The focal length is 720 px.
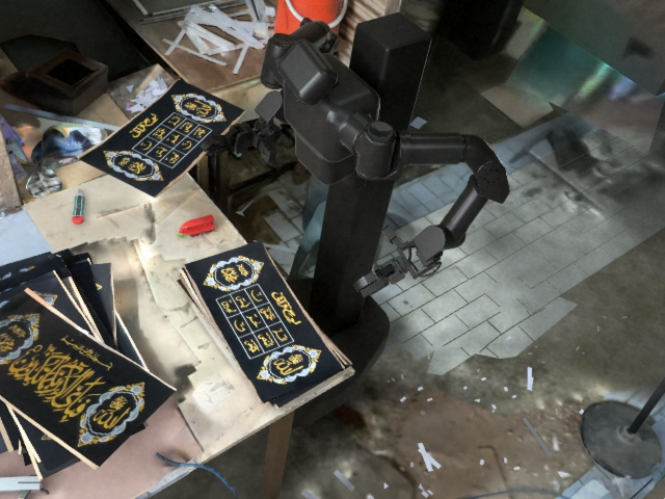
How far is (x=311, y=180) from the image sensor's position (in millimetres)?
3452

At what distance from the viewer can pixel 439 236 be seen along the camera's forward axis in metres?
2.011

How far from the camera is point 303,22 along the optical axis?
2.298 metres

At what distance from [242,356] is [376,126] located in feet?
2.451

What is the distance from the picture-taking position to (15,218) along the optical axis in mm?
2297

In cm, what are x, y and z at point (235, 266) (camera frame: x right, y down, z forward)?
(-30.4, 5.4, 224.8)

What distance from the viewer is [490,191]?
1909mm

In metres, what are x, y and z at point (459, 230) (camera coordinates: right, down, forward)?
(0.358, -0.054, 2.023)

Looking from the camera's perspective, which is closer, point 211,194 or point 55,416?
point 55,416

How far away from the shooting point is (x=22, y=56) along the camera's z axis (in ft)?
9.871

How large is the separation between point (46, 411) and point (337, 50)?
6.814 feet

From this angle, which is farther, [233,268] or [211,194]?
[211,194]

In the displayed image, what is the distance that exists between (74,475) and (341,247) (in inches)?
43.86

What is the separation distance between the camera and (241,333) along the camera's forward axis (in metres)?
2.089

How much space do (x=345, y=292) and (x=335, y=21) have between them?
1156 mm

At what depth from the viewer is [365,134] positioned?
180.7 cm

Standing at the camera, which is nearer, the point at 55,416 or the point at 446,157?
the point at 55,416
